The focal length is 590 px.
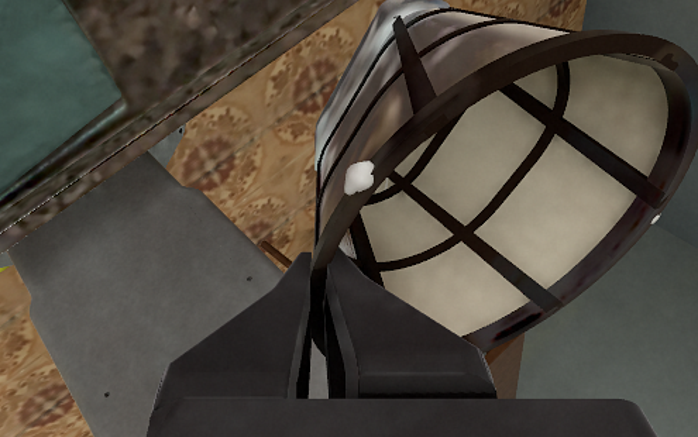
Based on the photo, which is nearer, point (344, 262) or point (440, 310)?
point (344, 262)

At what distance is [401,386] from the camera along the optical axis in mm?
84

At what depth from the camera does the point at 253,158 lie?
183.3cm

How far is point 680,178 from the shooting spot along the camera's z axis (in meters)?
0.179

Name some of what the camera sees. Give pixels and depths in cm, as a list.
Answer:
- mesh filter basket [470,178]: 21.5 cm
- green cloth [20,76]: 36.0 cm

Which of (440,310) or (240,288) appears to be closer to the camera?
(440,310)

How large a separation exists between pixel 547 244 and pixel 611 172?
0.107 ft

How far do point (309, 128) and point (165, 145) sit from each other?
878mm

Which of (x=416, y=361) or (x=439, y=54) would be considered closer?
(x=416, y=361)

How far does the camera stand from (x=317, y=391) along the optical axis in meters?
0.399

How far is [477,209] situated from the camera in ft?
0.710

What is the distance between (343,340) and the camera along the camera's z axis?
4.08 inches

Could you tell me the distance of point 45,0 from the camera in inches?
13.62

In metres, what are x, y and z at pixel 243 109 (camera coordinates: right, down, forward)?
(-0.310, -0.319, 1.696)

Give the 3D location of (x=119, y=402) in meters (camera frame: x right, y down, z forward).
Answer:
(-0.169, 0.135, 0.418)

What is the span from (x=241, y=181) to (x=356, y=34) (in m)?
0.582

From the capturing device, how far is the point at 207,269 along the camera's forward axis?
47.5 cm

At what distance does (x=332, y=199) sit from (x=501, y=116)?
84mm
